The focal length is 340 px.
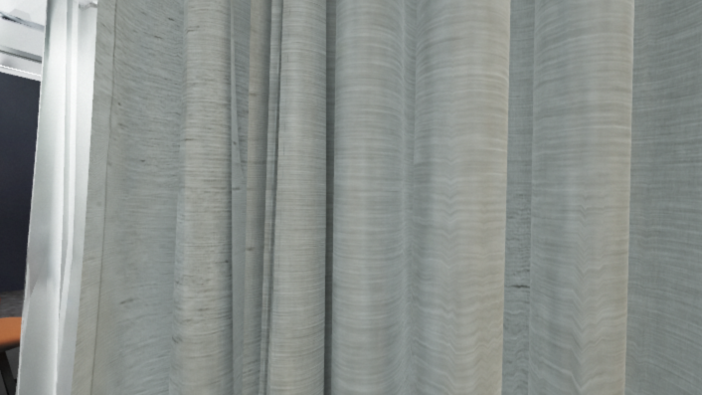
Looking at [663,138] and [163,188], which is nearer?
[663,138]

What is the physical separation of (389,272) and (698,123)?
225mm

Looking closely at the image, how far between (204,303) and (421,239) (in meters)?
0.187

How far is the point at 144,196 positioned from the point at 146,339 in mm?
142

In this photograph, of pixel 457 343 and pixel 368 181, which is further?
pixel 368 181

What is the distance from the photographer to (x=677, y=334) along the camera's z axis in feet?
0.770

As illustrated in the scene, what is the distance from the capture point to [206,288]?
0.885ft

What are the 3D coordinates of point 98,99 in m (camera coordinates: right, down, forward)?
(-0.199, -0.077, 0.268)

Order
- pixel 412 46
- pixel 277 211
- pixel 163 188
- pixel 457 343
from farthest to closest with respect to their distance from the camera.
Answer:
pixel 163 188
pixel 412 46
pixel 277 211
pixel 457 343

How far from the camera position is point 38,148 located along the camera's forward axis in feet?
5.282

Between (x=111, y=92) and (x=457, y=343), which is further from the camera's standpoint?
(x=111, y=92)

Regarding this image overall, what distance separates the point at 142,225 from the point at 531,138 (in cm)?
35.7

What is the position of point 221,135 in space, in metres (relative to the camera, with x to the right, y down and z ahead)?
(-0.103, -0.049, 0.270)

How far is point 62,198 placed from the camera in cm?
164.6

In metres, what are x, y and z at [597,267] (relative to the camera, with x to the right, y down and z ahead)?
(0.123, 0.035, 0.169)

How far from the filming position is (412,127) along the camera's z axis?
0.273 meters

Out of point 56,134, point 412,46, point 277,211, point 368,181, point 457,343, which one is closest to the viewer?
point 457,343

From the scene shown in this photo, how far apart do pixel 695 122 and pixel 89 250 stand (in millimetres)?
441

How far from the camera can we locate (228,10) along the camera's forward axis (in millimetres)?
269

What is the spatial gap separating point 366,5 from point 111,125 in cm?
23.6

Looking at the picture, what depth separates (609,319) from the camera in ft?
0.556

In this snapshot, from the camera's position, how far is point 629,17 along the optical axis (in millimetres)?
166

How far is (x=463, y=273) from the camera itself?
168 millimetres
